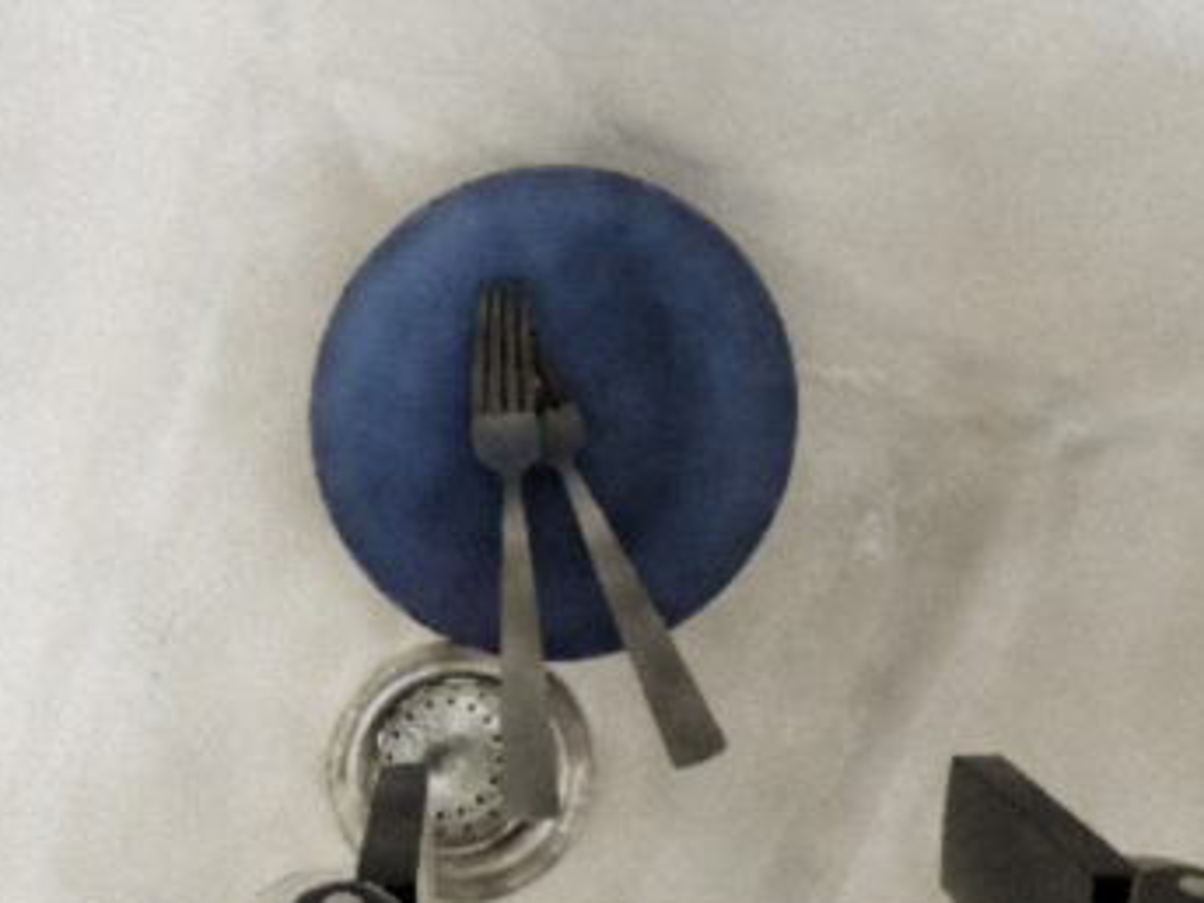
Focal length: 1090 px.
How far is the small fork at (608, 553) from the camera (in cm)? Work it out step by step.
Actual span ~ 16.0 cm
Endpoints: (535, 388), (702, 762)
Apparent span = sqrt((702 - 535)**2 + (762 - 388)**2) = 410 px
Distance = focal length * actual span / apparent span = 1090 * 16.0 / 410 = 42.5 cm
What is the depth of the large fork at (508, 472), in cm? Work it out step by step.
Actual span ~ 20.5 cm
Endpoints: (499, 283), (526, 821)
Apparent span = sqrt((526 - 499)**2 + (821 - 283)**2) = 539 px
Distance = focal length * actual span / apparent span = 1090 * 20.5 / 539 = 41.5 cm
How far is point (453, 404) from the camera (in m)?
0.435
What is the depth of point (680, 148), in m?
0.365
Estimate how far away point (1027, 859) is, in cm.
13.5
